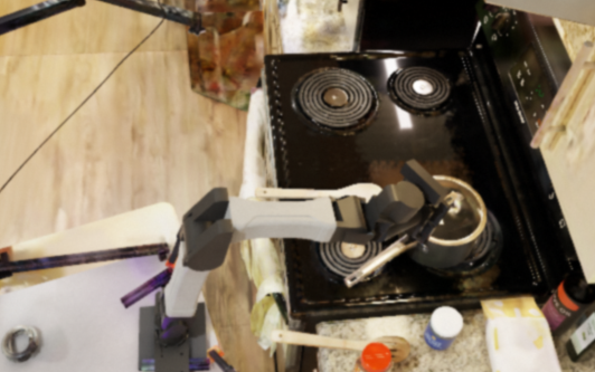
[INFO] distance between the wooden spatula located at (405,346) and the dark bottle located at (574,306): 0.35 meters
[INFO] depth reading for the dark bottle located at (574,306): 1.39 meters
[INFO] which nearer point (266,320) or the wooden spatula located at (405,346): the wooden spatula located at (405,346)
